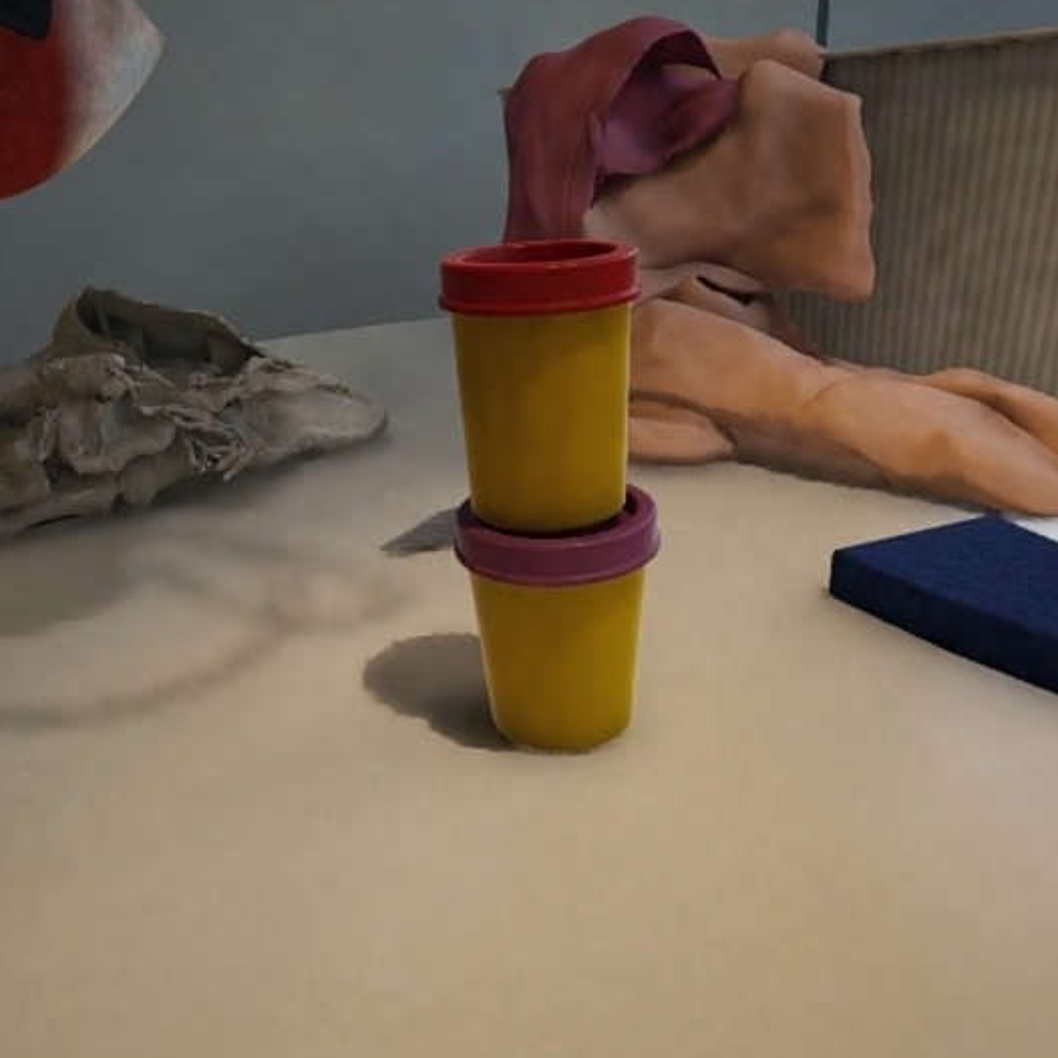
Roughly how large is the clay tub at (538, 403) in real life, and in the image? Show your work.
Real span ≈ 6.7 cm
Edge pixels: (540, 241), (540, 530)
Apparent span = 530 - 241 = 289 px
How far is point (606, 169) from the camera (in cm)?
43.4
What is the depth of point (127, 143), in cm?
91.6
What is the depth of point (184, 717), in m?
0.265
